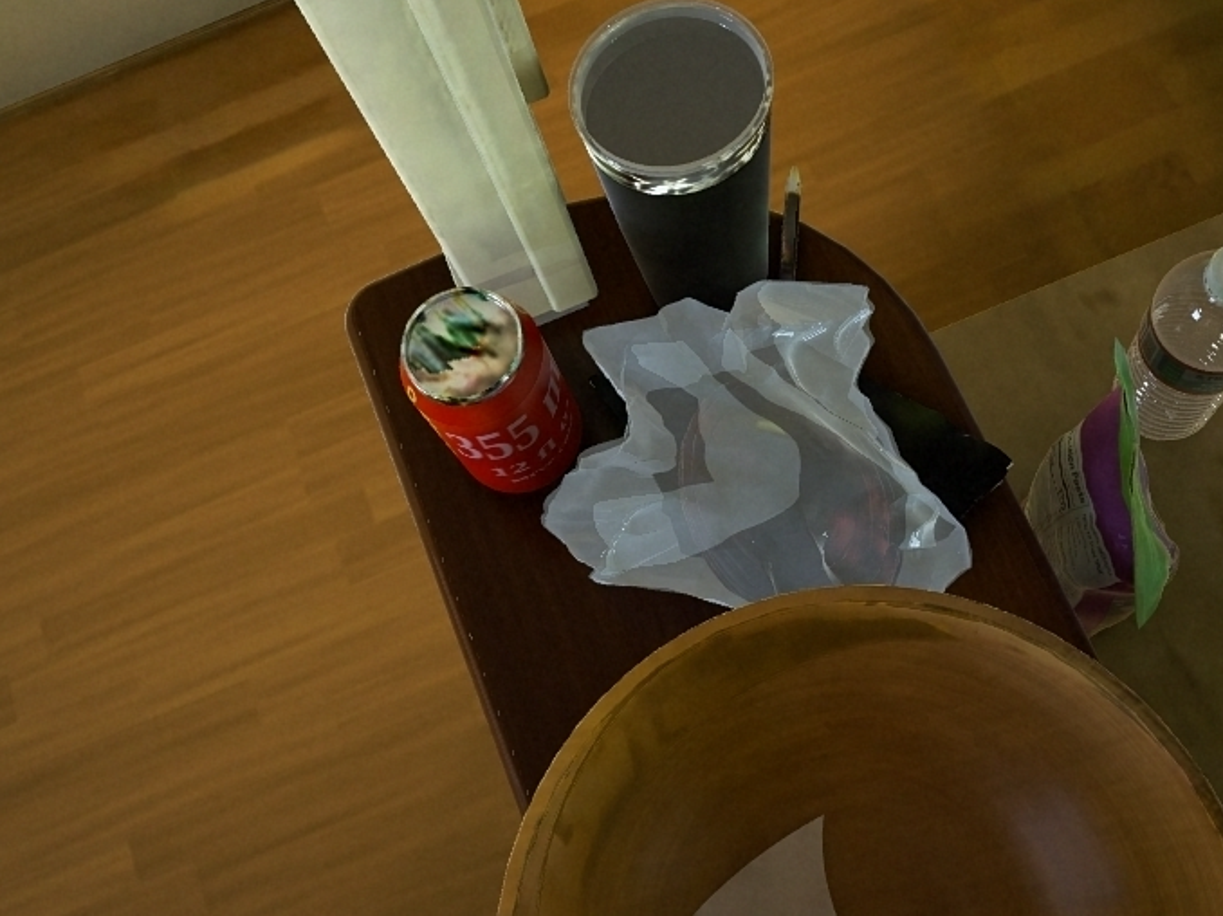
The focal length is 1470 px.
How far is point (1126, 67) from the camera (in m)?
1.947
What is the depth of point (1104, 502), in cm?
72.0
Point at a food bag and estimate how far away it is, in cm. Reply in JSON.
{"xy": [1083, 480], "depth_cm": 73.7}
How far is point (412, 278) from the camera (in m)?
0.812
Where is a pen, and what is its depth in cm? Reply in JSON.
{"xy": [789, 226], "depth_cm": 78.4}
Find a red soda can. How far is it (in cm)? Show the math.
Pixel: (477, 401)
Opposite edges: (429, 423), (551, 357)
Span in the image = √((551 - 429)² + (423 - 357)²) = 139 px
True span ≈ 6.3 cm
Depth = focal length × true span / span in the image = 1470 × 6.3 / 139 = 66.6 cm
